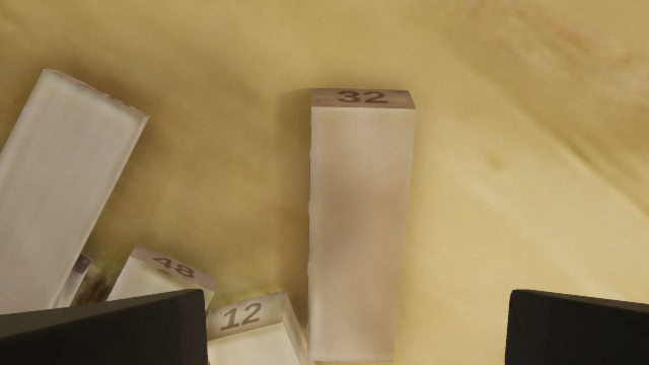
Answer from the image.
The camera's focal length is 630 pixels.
Between pixel (353, 135) and pixel (317, 330), what's closest to the camera? Answer in a sentence.
From the camera's viewpoint, the closer of pixel (353, 135) and pixel (317, 330) is pixel (353, 135).
how much deeper in the frame is pixel (315, 303) than pixel (541, 303)
Answer in a sentence.
Along the depth axis, pixel (315, 303) lies beyond pixel (541, 303) by 0.065 m.
Judge whether pixel (185, 271) lies more than 0.07 m away from the camera. Return a boolean.
true
Can you tell how far pixel (312, 362) is from the camera? Answer in a sentence.
The estimated depth of pixel (312, 362) from the camera is 0.170 m.
Distance of pixel (348, 323) from the lens? Answer in a sentence.
From where the picture was taken, pixel (348, 323) is about 0.150 m away.
Determine the distance from pixel (312, 362) to pixel (315, 303). Answer in a sentence.
The segment joining pixel (312, 362) and pixel (315, 303) has a length of 0.030 m.
